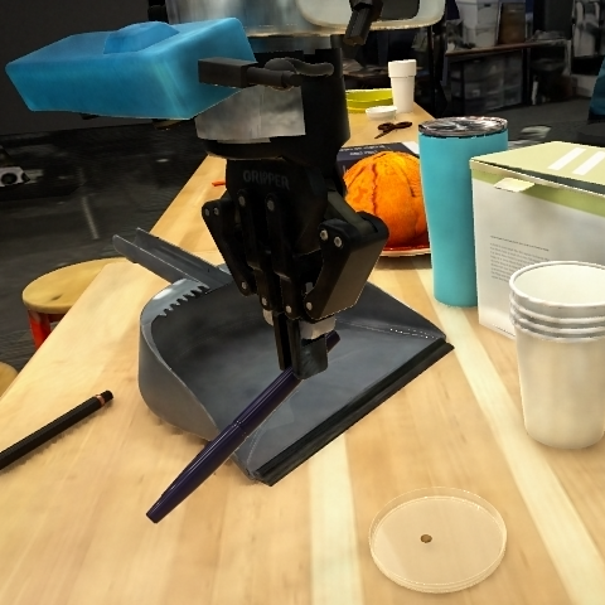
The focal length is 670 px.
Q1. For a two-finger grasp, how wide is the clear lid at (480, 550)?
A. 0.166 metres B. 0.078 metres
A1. B

